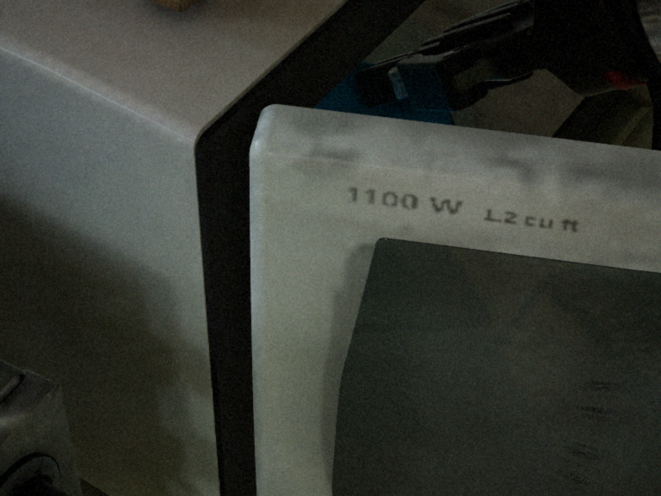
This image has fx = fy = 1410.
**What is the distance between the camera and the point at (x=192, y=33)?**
I'd estimate 51.8 cm.

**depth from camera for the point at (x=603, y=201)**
The camera is 46.9 cm from the point at (x=603, y=201).

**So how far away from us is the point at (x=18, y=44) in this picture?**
Maybe 51.3 cm.

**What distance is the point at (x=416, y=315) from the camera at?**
Approximately 51.7 cm.

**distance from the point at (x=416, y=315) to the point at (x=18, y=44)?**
It comes to 17.5 cm.

